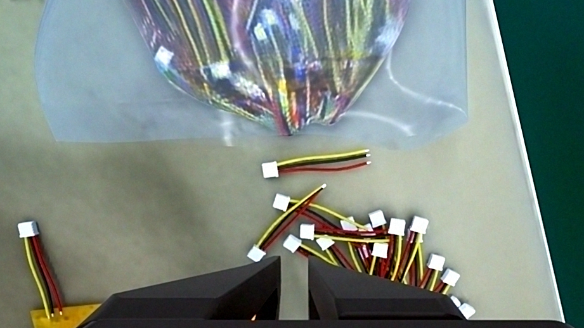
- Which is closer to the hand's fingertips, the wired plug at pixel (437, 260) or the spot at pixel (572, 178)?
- The wired plug at pixel (437, 260).
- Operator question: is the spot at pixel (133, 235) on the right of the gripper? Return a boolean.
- False
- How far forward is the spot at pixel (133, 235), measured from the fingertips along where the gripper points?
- Approximately 2.8 cm.
